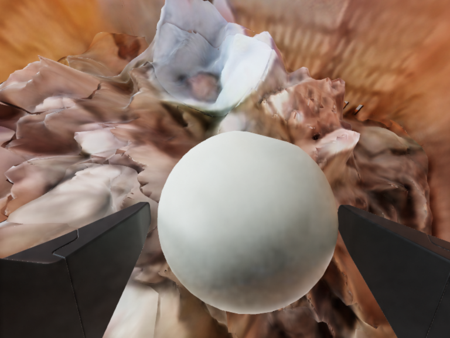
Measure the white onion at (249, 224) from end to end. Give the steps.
Real span ≈ 6.5 cm
Opposite edges: (159, 202), (335, 246)
Span in pixels = √((335 - 159)² + (246 - 202)²) = 181 px
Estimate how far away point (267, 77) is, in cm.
16.4
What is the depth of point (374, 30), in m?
0.185
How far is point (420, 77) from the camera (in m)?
0.208
